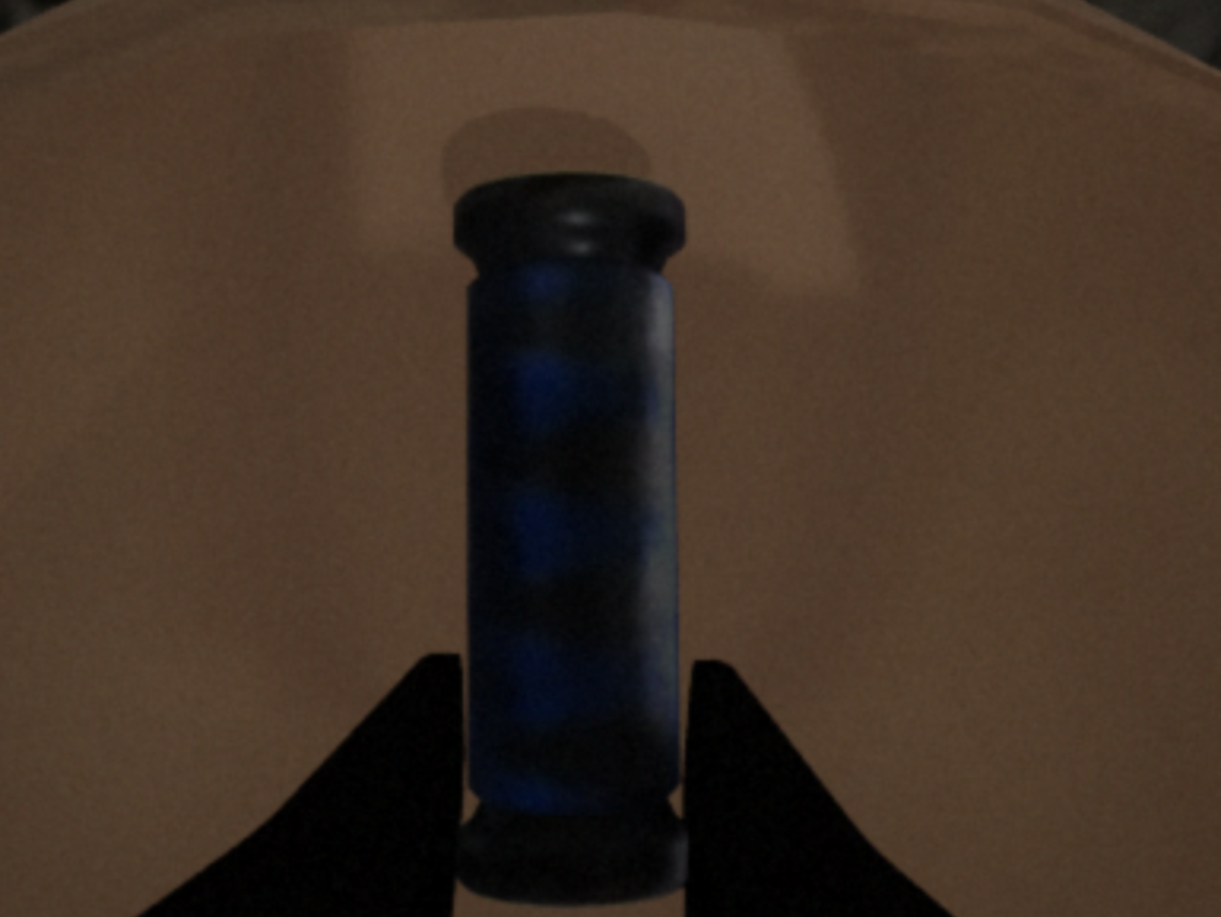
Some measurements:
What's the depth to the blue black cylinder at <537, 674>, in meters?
0.105

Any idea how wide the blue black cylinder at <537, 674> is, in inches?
0.7

